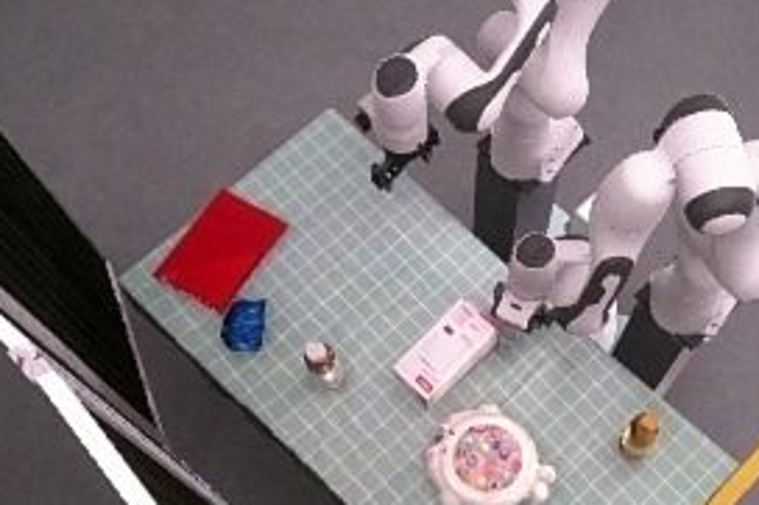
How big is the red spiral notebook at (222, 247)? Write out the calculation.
Actual span ~ 25.3 cm
Endpoints: (184, 298), (254, 206)
Apparent span = sqrt((254 - 184)**2 + (298 - 206)**2) = 116 px
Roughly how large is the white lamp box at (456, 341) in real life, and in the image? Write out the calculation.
Actual span ~ 21.4 cm
Endpoints: (410, 388), (483, 315)
Apparent span = sqrt((483 - 410)**2 + (388 - 315)**2) = 103 px
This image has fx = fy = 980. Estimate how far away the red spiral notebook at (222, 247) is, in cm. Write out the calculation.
Distance from the camera = focal length * actual span / apparent span = 980 * 25.3 / 116 = 213.7 cm
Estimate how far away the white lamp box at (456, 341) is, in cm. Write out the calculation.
Distance from the camera = focal length * actual span / apparent span = 980 * 21.4 / 103 = 203.6 cm
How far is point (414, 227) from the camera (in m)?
2.153
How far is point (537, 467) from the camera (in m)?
1.940
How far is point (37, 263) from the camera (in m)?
1.996
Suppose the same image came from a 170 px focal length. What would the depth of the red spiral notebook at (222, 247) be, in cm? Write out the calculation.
Distance from the camera = focal length * actual span / apparent span = 170 * 25.3 / 116 = 37.1 cm
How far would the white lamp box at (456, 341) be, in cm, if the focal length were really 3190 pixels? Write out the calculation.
Distance from the camera = focal length * actual span / apparent span = 3190 * 21.4 / 103 = 662.8 cm
